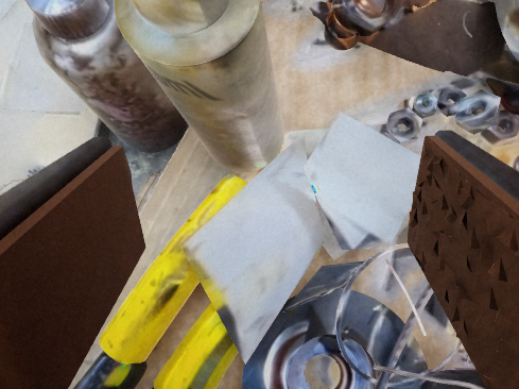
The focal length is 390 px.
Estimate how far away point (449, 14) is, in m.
0.21
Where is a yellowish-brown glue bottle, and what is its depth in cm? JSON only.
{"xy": [212, 94], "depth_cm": 13.3}
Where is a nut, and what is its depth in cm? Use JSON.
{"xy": [506, 124], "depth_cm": 21.7}
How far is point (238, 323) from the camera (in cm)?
17.0
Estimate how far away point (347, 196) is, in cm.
19.8
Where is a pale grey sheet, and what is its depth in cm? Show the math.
Position in the image: (355, 197)
Endpoints: (306, 161), (405, 215)
Span in pixels = √((405 - 306)² + (215 - 161)²) = 113 px
Real span ≈ 5.7 cm
Distance = focal length · real span / span in pixels = 390 · 5.7 / 113 = 19.7 cm
